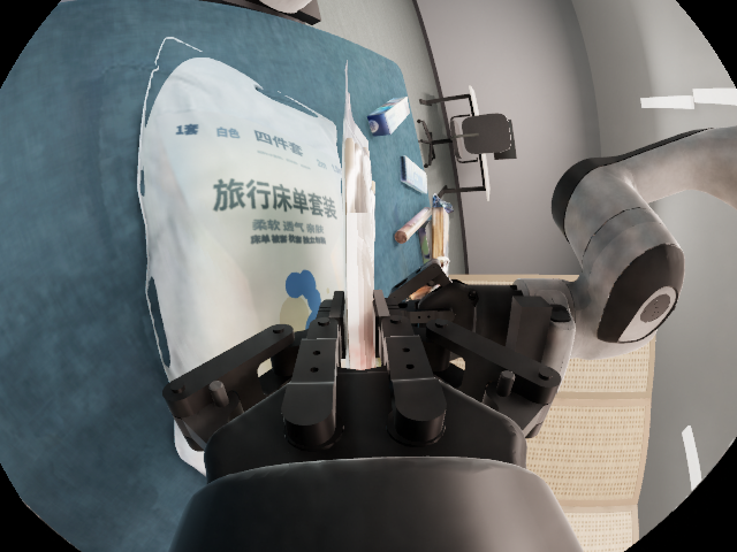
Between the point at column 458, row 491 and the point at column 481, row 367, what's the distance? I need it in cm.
7.3
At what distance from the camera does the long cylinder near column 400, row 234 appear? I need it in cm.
49.5
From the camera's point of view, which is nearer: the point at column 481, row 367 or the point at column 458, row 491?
point at column 458, row 491
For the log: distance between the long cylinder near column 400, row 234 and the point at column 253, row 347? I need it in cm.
42.3
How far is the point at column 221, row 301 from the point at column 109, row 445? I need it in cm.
13.2
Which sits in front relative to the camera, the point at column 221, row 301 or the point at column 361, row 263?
point at column 361, row 263
